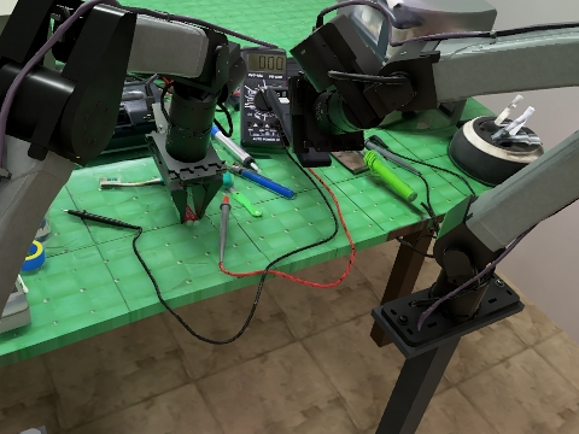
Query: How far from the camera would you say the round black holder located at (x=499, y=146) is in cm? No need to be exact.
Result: 107cm.
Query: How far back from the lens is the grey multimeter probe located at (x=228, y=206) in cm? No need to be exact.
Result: 91cm.
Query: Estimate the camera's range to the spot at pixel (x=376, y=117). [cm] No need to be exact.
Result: 70cm.
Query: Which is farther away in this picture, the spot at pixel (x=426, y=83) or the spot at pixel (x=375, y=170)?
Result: The spot at pixel (x=375, y=170).
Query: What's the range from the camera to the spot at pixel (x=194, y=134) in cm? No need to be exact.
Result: 78cm.
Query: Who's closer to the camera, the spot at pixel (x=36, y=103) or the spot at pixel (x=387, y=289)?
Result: The spot at pixel (x=36, y=103).
